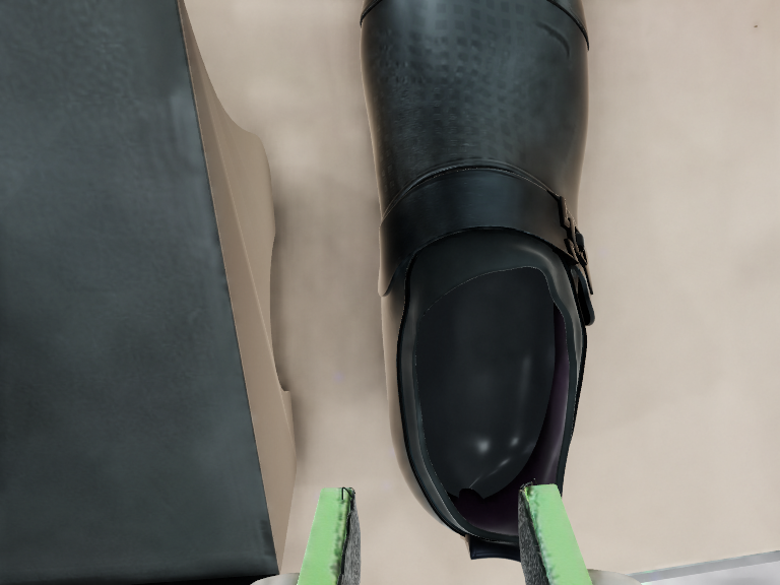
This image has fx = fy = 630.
How far to the side of the end effector does pixel x=637, y=370 lie?
A: 10.6 centimetres to the left
B: 10.6 centimetres to the right
Answer: B: 10.6 centimetres to the right
what's the forward distance to pixel x=777, y=159 from the fingertips along the tool axis
A: 31.8 centimetres
B: 4.8 centimetres
C: 9.0 centimetres
D: 16.9 centimetres
Answer: D: 16.9 centimetres
Along the approach direction, how far is pixel x=354, y=471 past the fingertips?
A: 2.5 centimetres
B: 14.7 centimetres
C: 8.2 centimetres
D: 4.5 centimetres
Answer: B: 14.7 centimetres
I need to center on pixel x=777, y=159. Shift left or right?
A: left
B: right
Answer: B: right
Should the jaws be shifted right to match up with pixel x=354, y=471?
A: Yes
B: No
Answer: B: No
Find how much pixel x=777, y=159 is above or below the end effector axis, per the wrist camera.
A: 7.0 centimetres up
B: 7.0 centimetres down
Answer: A: 7.0 centimetres up
How much does the wrist need to advance for the fingertips to be even with pixel x=637, y=370?
A: 37.5 centimetres
B: 24.7 centimetres
C: 57.1 centimetres
D: 16.2 centimetres
Answer: D: 16.2 centimetres
